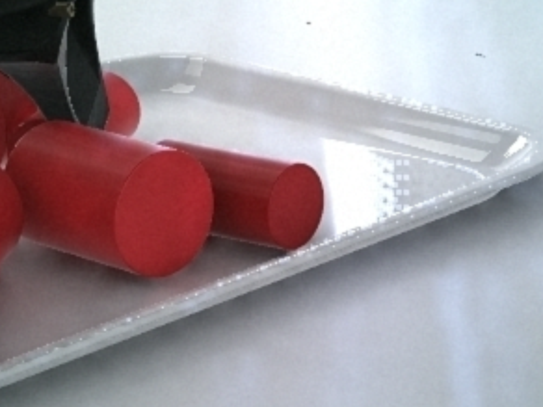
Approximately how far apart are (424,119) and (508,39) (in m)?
0.116

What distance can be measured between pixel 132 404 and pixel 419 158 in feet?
0.611

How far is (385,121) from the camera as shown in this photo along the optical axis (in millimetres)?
1027

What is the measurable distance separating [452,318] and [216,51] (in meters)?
0.277

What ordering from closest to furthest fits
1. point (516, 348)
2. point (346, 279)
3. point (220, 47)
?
point (516, 348) < point (346, 279) < point (220, 47)

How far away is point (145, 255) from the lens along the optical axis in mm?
918

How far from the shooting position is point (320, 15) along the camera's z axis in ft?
3.849

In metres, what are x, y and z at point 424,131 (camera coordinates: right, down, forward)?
(0.045, -0.021, 1.015)

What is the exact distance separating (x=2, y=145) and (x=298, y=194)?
0.106 meters

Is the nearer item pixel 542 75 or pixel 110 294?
pixel 110 294

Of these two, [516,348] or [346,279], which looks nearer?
[516,348]

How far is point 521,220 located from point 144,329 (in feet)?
0.407

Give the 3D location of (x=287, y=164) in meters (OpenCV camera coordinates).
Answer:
(0.004, -0.011, 0.931)

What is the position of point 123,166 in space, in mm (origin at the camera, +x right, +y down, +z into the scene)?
(-39, -10, 913)

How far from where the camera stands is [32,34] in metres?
0.923

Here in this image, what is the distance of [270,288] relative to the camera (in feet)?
3.013

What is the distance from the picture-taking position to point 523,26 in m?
1.139

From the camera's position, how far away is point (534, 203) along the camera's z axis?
0.967 m

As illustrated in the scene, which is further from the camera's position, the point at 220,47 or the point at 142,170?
the point at 220,47

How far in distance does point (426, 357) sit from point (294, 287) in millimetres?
68

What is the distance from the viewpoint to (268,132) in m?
1.042

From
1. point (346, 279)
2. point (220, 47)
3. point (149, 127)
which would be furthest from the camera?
point (220, 47)

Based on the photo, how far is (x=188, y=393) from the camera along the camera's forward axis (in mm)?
851
